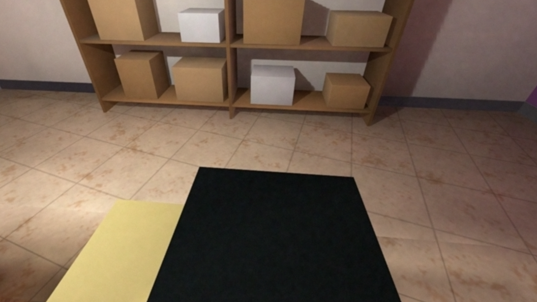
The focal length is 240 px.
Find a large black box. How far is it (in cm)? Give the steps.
Pixel: (294, 259)
Edges: (156, 277), (398, 293)
Size in pixels = sqrt((398 - 156)^2 + (293 - 277)^2) = 243 px
True size: about 43.8 cm
Distance = focal length * true size / size in pixels = 240 * 43.8 / 243 = 43.3 cm
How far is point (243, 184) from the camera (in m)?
0.64
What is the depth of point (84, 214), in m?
1.30
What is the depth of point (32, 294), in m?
0.98
